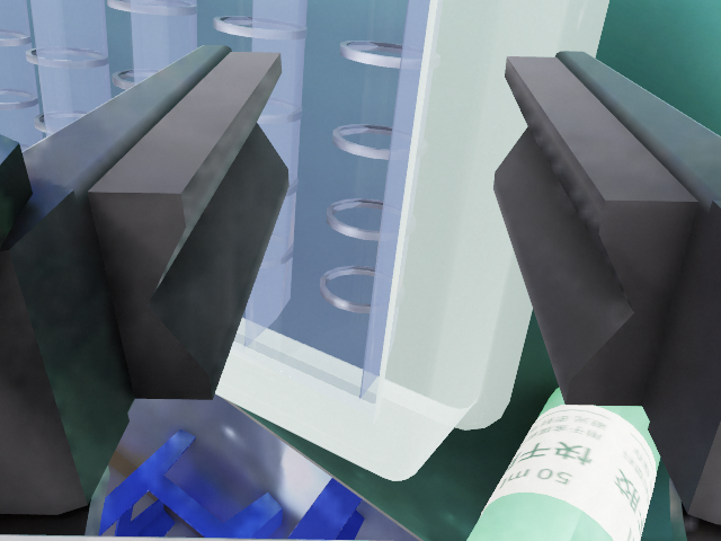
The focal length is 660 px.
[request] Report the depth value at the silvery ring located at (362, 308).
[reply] about 7.7 inches
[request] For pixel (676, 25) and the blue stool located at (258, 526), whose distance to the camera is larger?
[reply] the blue stool located at (258, 526)
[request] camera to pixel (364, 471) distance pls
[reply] about 10.2 inches
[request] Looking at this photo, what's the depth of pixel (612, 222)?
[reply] about 2.1 inches
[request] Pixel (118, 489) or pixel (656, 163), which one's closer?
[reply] pixel (656, 163)
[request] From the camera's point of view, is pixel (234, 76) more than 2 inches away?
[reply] yep
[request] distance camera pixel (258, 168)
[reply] about 3.8 inches
